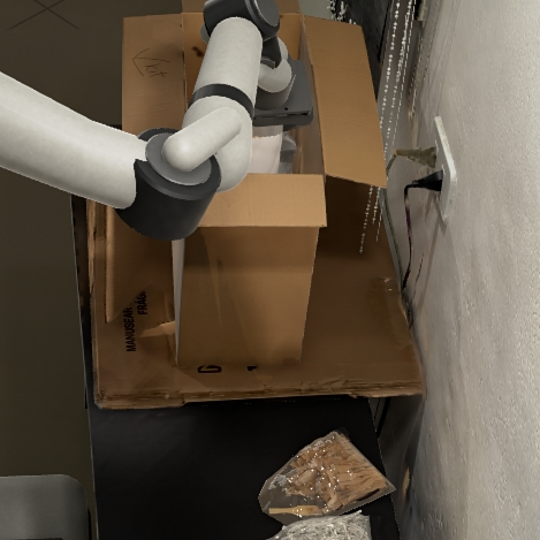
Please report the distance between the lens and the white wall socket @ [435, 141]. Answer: 2.07m
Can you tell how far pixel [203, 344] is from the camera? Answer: 2.12m
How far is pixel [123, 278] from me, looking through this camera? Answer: 2.24m
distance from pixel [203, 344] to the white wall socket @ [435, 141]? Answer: 0.38m
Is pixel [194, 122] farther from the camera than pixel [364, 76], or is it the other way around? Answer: pixel [364, 76]
